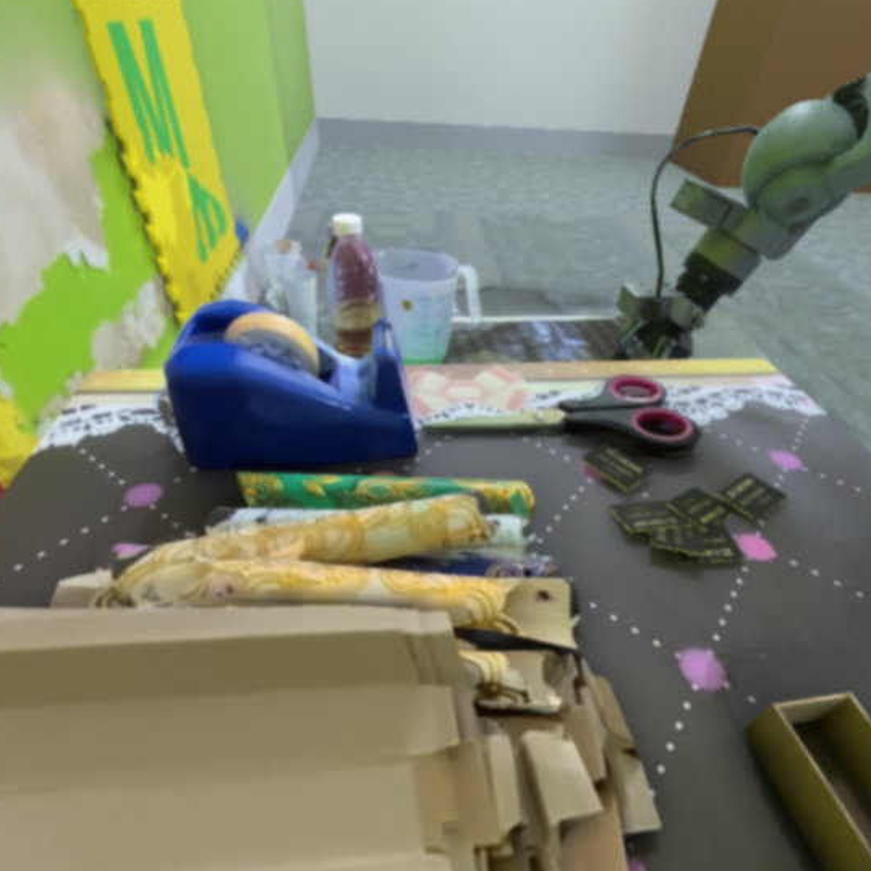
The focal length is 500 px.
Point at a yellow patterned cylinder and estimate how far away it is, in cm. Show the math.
Location: (557, 617)
Opposite edges: (170, 566), (579, 614)
Size in pixels = √((579 − 170)² + (614 − 566)²) = 412 px
Physical size ≈ 11.9 cm
Depth = focal length × physical size ÷ size in pixels = 500 × 11.9 ÷ 412 = 14.4 cm
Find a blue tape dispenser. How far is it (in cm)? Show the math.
Location: (337, 416)
Opposite edges: (167, 386), (407, 381)
Size in pixels = √((407 − 167)² + (386 − 381)²) = 240 px
Physical size ≈ 9.0 cm
Depth = focal length × physical size ÷ size in pixels = 500 × 9.0 ÷ 240 = 18.8 cm
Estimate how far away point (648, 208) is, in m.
1.469
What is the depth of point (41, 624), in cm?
13.3
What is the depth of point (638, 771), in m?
0.132
